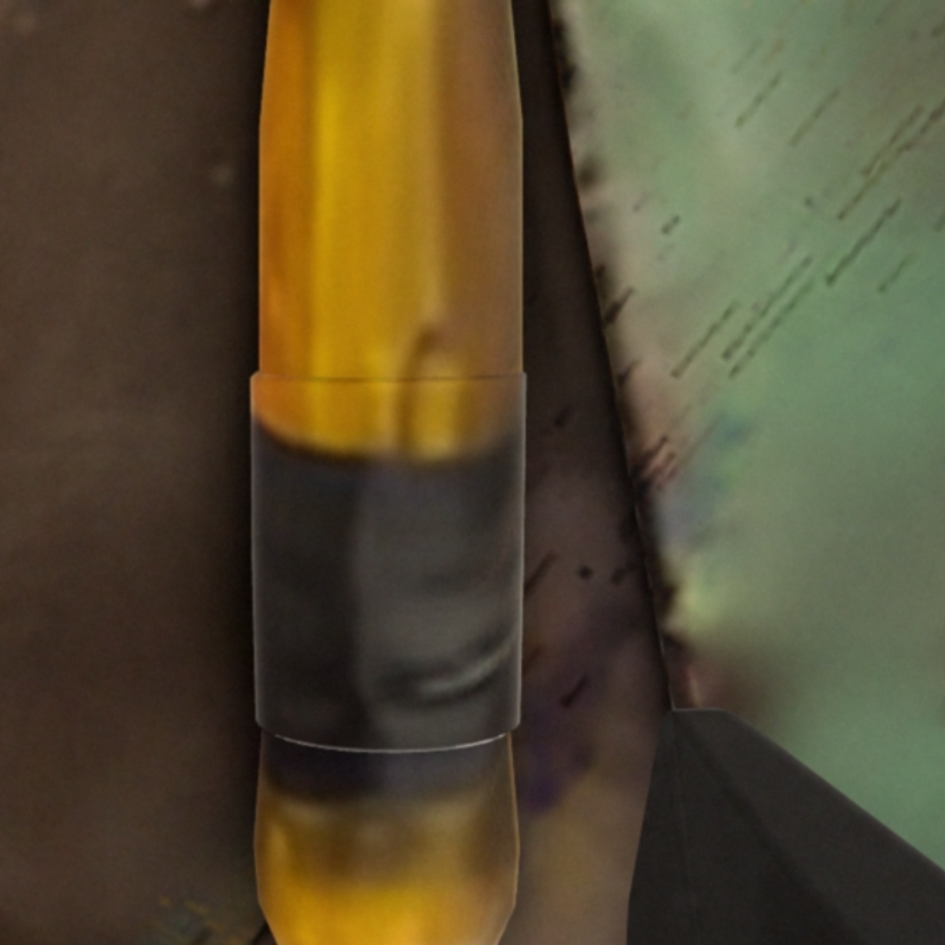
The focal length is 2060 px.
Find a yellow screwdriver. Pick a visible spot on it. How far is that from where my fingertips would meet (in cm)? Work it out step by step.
Where the fingertips would meet: pixel (259, 840), depth ≈ 9.5 cm
Yellow screwdriver: pixel (362, 293), depth ≈ 12.7 cm
Ahead = object depth - fingertip depth = 12.7 - 9.5 = 3.2 cm
Right of the fingertips ≈ 0.8 cm
Down from the fingertips ≈ -2.9 cm
Straight-line distance = sqrt(ahead^2 + right^2 + down^2) = sqrt(3.2^2 + 0.8^2 + (-2.9)^2) = 4.4 cm
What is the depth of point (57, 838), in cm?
15.0
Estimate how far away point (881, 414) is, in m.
0.141
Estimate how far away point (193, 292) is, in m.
0.144
